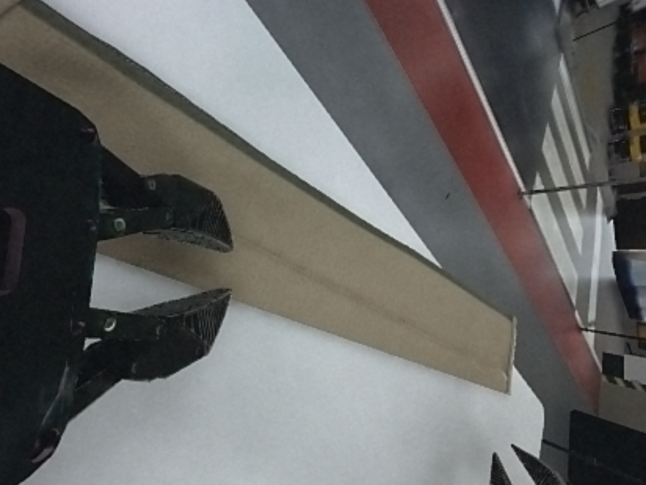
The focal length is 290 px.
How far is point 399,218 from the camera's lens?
1.190 ft

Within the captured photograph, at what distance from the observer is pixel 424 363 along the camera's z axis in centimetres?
38.3

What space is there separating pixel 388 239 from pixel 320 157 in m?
0.13

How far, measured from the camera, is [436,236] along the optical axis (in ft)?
6.27

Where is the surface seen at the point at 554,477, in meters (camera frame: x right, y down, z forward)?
(0.282, 0.283, 0.370)

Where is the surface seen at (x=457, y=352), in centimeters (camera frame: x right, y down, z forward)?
(19.7, 15.8, 43.1)

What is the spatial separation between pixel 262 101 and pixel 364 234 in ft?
0.55

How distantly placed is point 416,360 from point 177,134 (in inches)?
14.11

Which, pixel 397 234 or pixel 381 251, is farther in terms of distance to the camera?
pixel 397 234

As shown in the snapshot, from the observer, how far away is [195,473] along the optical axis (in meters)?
0.21

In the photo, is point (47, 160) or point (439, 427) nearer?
point (47, 160)

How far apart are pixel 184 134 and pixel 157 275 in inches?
3.97

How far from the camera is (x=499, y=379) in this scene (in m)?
0.52

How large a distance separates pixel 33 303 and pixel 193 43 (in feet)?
0.74

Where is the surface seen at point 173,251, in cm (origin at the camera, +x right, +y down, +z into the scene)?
(-10.1, 0.5, 19.5)

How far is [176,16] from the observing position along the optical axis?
0.654ft

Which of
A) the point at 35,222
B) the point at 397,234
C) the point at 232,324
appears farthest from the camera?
the point at 397,234

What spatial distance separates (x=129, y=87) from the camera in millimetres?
180

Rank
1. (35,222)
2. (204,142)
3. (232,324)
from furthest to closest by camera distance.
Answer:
(232,324)
(204,142)
(35,222)

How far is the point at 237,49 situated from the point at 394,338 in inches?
13.05

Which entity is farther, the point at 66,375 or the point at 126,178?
the point at 126,178

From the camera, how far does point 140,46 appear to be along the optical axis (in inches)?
7.33

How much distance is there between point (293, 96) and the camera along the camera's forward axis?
0.864 ft
